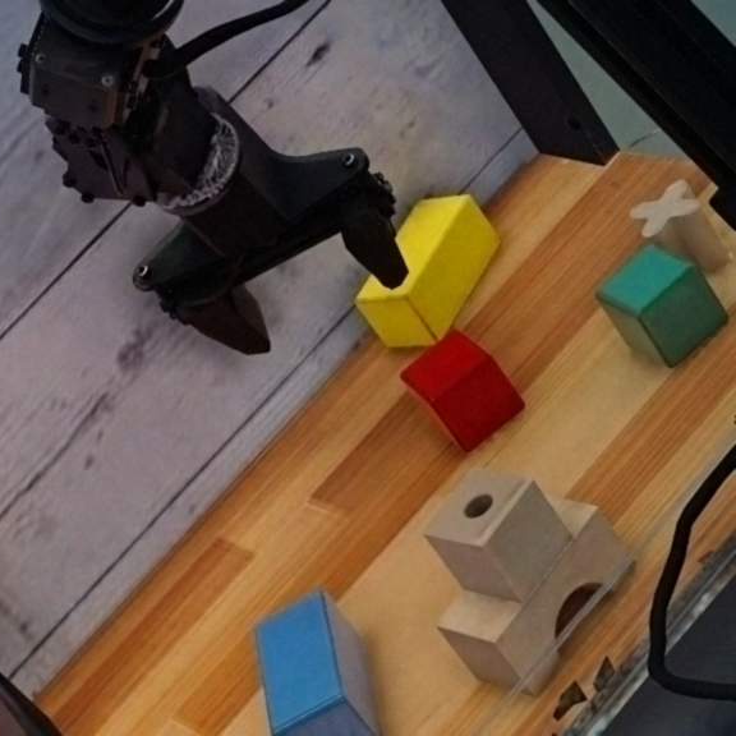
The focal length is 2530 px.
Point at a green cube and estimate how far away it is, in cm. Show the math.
Position in the image: (675, 295)
Opposite edges: (626, 264), (698, 346)
Apparent span = sqrt((698 - 626)**2 + (346 - 264)**2) = 109 px
Physical span ~ 4.0 cm
Distance = focal length * physical span / apparent span = 2530 * 4.0 / 109 = 92.8 cm
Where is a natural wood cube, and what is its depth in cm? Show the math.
Position in the image: (501, 542)
Opposite edges: (450, 496), (546, 571)
Apparent span = sqrt((546 - 450)**2 + (571 - 496)**2) = 122 px
Physical span ~ 4.0 cm
Distance = focal length * physical span / apparent span = 2530 * 4.0 / 122 = 83.0 cm
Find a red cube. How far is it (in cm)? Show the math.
Position in the image: (484, 403)
Opposite edges: (430, 348), (495, 430)
Apparent span = sqrt((495 - 430)**2 + (430 - 348)**2) = 105 px
Physical span ~ 4.0 cm
Distance = focal length * physical span / apparent span = 2530 * 4.0 / 105 = 96.4 cm
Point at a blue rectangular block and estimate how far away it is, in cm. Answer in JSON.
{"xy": [325, 685], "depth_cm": 85.2}
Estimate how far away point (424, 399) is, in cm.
94.3
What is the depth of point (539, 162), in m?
1.073
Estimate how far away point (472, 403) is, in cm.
94.3
